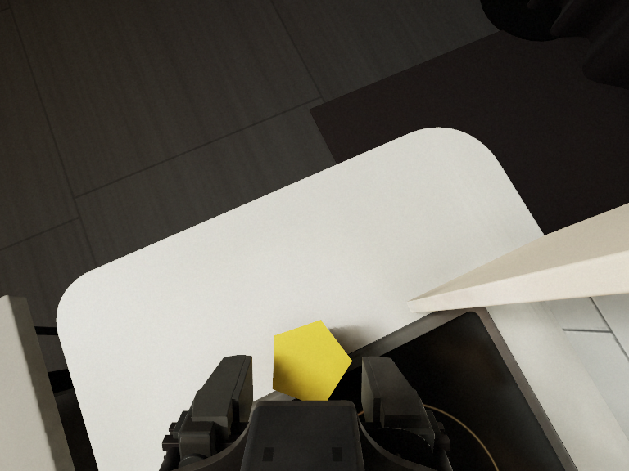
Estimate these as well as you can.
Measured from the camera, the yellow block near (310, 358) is 0.182 m away.
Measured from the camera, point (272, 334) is 0.224 m away.
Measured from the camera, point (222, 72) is 0.902 m away.
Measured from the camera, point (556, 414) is 0.214 m away.
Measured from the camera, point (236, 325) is 0.225 m away.
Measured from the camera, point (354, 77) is 0.899 m away.
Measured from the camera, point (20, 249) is 0.801 m away.
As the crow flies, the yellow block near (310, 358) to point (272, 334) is 0.049 m.
